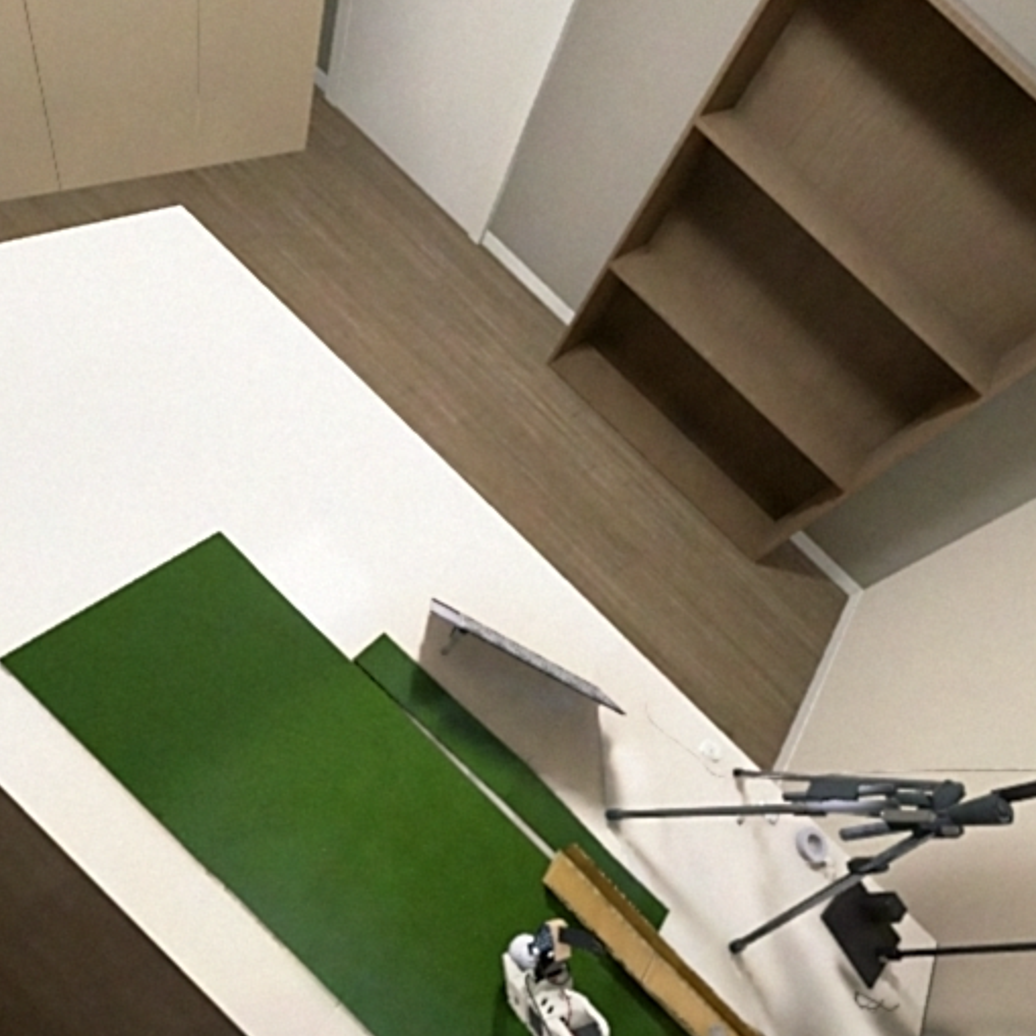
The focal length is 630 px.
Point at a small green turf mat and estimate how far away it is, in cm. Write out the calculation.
Pixel: (564, 823)
Opposite edges: (368, 644), (663, 924)
Span in pixels = √((663 − 368)² + (924 − 644)²) = 407 px
True span ≈ 62.1 cm
Distance from the camera = focal length × true span / span in pixels = 630 × 62.1 / 407 = 96.1 cm
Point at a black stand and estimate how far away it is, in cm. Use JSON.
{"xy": [868, 953], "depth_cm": 108.1}
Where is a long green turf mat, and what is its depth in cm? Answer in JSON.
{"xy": [385, 896], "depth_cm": 81.7}
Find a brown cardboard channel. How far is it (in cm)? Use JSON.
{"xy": [664, 982], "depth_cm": 91.0}
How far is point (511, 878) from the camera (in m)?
0.895
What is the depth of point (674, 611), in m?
2.295
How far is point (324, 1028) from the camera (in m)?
0.734
